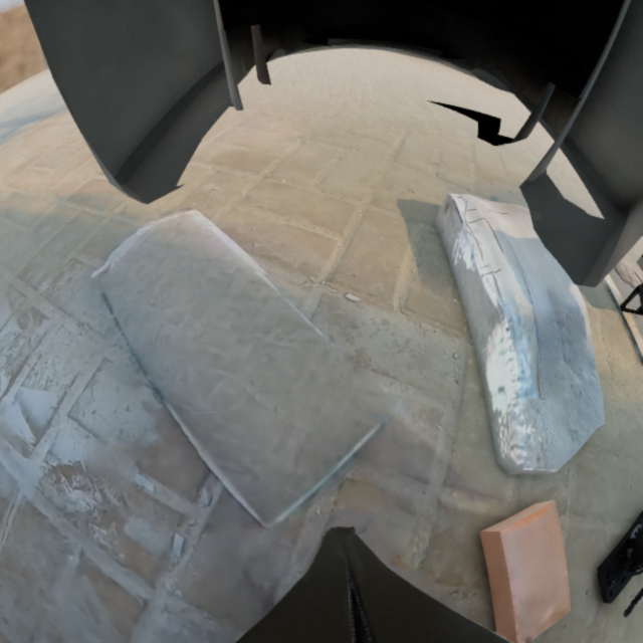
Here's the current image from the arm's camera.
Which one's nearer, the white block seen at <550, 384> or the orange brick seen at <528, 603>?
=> Pretty sure it's the orange brick.
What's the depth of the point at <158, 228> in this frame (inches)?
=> Depth: 18.2 inches.
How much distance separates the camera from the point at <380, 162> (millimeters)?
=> I'd estimate 659 millimeters.
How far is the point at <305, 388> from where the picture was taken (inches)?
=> Looks like 13.6 inches.
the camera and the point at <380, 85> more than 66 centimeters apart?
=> Yes
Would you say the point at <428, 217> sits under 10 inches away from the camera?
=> No
